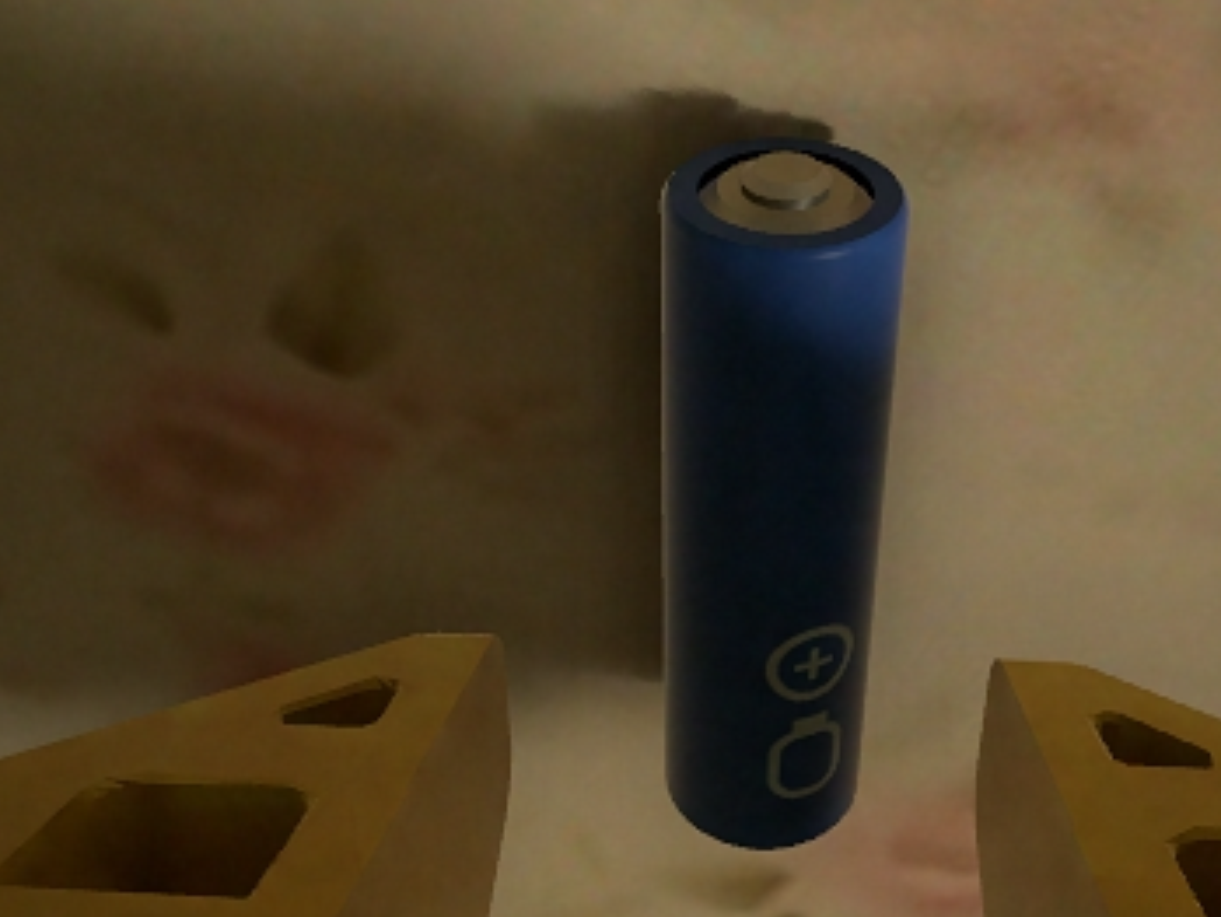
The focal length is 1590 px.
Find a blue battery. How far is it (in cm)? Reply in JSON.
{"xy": [778, 250], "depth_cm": 8.4}
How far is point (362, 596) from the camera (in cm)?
12.0
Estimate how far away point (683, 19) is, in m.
0.093
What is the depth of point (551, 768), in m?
0.130
